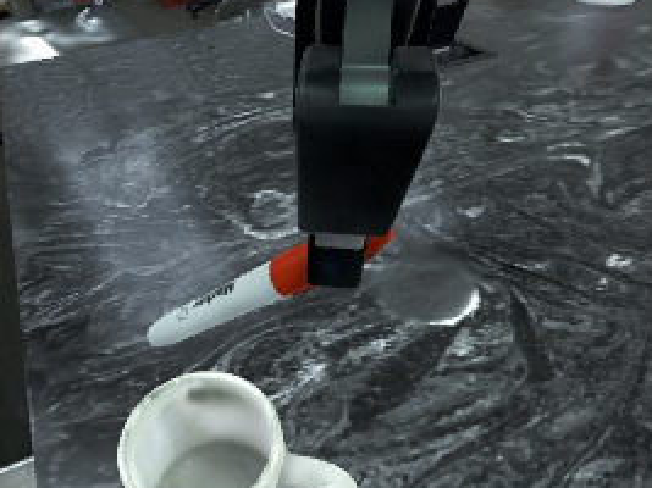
Of the two, the spot at pixel 553,369 and the spot at pixel 492,477, the one nearest the camera is the spot at pixel 492,477.
The z-distance from the camera to the spot at pixel 81,481 is three hundred four millimetres.
The estimated depth of the spot at pixel 399,440 from the camera is three hundred fifty-five millimetres.
Measured point to point, the spot at pixel 643,140 and the spot at pixel 399,440 are six hundred thirteen millimetres apart.
As far as I can tell, the spot at pixel 643,140 is seven hundred fifty millimetres from the camera.
The camera is separated from the spot at pixel 369,28 by one hundred two millimetres.
The estimated distance from the spot at pixel 369,28 to the spot at pixel 306,115 is twenty-three millimetres.
